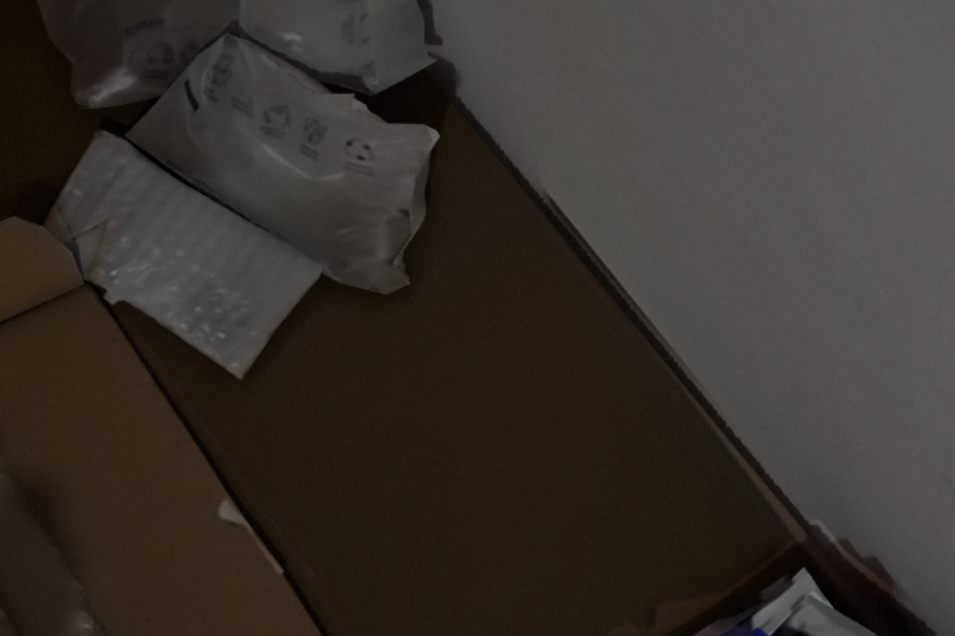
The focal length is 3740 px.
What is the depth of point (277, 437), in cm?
188.0
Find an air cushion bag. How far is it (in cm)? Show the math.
Position in the image: (279, 174)
Edges: (160, 98), (421, 222)
Apparent span = sqrt((421 - 160)^2 + (222 - 98)^2) = 289 px
Physical span ≈ 15.3 cm
Distance = focal length * physical span / apparent span = 3740 * 15.3 / 289 = 198.0 cm
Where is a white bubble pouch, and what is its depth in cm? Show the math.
Position in the image: (228, 311)
Edges: (63, 188), (280, 323)
Apparent span = sqrt((280 - 63)^2 + (323 - 188)^2) = 256 px
Physical span ≈ 13.9 cm
Distance = focal length * physical span / apparent span = 3740 * 13.9 / 256 = 203.1 cm
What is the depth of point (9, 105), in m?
1.996
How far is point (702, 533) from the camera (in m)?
1.862
